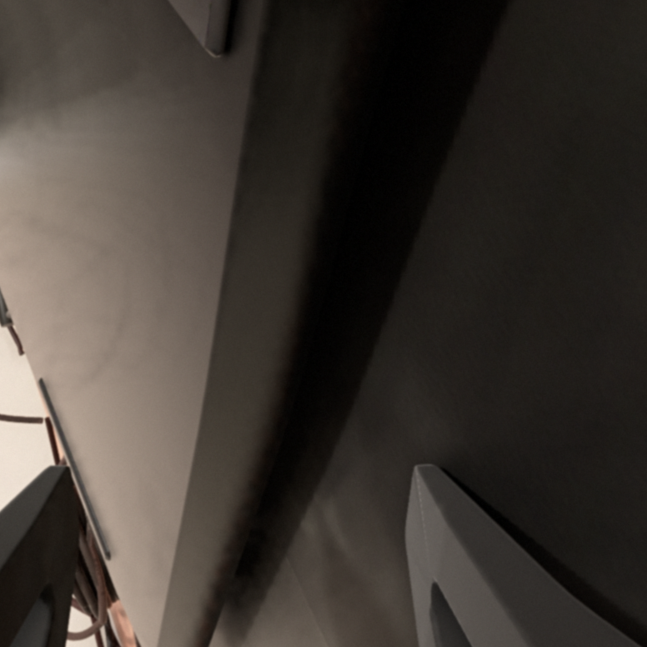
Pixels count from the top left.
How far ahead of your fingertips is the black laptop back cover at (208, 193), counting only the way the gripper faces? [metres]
0.009m.

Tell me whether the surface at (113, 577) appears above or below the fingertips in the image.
In the image, the surface at (113, 577) is below the fingertips.

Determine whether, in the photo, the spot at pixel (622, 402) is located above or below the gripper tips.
In the photo, the spot at pixel (622, 402) is above the gripper tips.

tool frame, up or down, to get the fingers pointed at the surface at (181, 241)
It's up.

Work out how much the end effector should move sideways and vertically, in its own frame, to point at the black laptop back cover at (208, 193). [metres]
You'd move 0.004m to the left and 0.042m up.

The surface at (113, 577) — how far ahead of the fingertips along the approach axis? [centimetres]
I'd say 8.9cm.

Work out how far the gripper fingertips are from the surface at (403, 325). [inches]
Around 1.3in, I'd say.

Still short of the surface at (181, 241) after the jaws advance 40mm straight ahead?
nope

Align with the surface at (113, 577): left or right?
Left, judging by the image.

